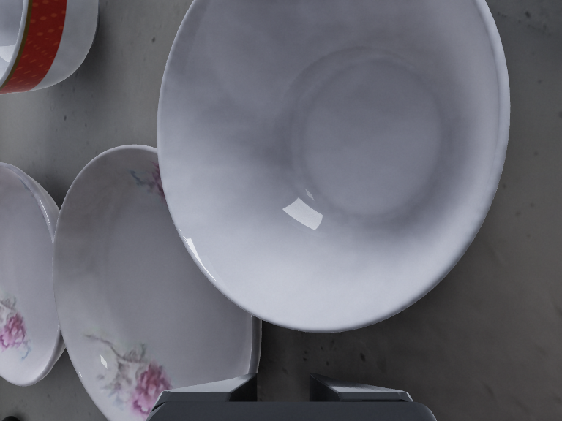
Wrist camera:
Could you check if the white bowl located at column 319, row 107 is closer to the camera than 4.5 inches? No
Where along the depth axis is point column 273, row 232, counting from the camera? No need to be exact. 7 inches
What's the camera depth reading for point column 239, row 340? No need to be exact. 9 inches
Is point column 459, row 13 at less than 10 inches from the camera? Yes
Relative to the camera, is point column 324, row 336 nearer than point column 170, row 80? No
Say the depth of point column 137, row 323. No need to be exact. 10 inches
